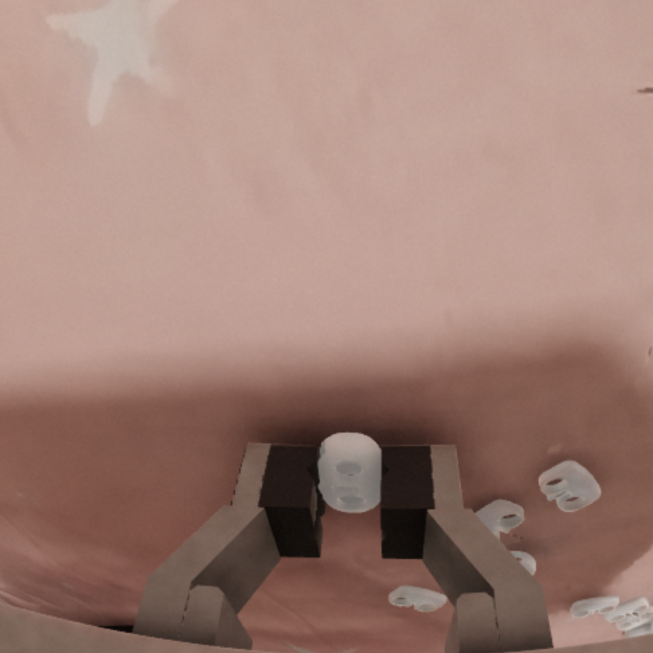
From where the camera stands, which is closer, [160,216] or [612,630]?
[160,216]

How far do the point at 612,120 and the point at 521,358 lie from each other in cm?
4.6

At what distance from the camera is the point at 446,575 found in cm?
8.3

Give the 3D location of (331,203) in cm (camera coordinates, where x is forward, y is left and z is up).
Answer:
(7.8, -0.1, 1.9)

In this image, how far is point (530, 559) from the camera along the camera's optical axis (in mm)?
122

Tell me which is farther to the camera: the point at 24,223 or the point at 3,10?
the point at 24,223

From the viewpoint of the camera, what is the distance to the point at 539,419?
0.327ft

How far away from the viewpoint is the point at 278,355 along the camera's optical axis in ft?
0.316

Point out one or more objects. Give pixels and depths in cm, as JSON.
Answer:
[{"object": "white oval shell", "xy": [366, 484], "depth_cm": 9.6}]

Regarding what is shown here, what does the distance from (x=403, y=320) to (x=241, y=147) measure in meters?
0.040

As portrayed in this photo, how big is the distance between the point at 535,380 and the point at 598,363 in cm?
1.3

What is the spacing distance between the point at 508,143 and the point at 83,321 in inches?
3.32

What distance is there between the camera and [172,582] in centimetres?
7.3

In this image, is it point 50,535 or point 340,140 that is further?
point 50,535

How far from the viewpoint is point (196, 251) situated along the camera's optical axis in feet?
0.282

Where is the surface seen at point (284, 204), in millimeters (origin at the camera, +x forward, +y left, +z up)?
(79, 7, 19)

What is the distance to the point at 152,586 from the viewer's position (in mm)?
72

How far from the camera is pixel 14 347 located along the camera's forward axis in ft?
0.337
